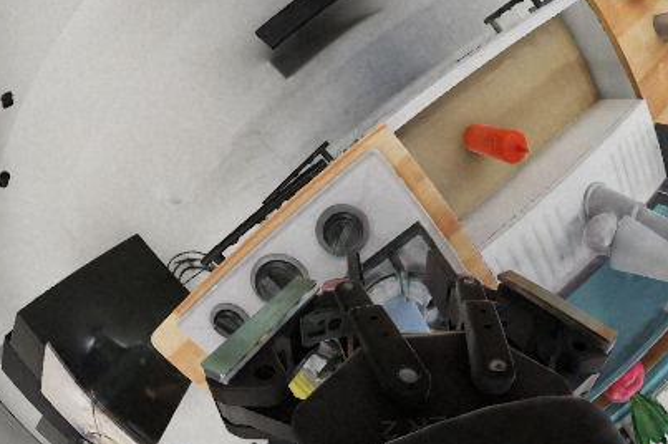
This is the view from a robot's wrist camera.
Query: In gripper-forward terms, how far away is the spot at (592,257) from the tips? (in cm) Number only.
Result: 11.3
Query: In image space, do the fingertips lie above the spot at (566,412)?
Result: yes
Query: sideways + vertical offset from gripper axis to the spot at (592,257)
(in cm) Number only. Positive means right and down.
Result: 28.9, 3.9
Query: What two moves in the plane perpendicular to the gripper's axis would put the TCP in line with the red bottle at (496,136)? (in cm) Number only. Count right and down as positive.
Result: 12.0, -8.0
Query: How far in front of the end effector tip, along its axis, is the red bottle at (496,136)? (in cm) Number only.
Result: 12.2
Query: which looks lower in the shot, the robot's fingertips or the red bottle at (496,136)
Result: the robot's fingertips
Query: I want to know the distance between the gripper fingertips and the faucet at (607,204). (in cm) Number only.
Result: 26.4
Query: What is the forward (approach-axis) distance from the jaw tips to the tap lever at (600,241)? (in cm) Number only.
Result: 5.6
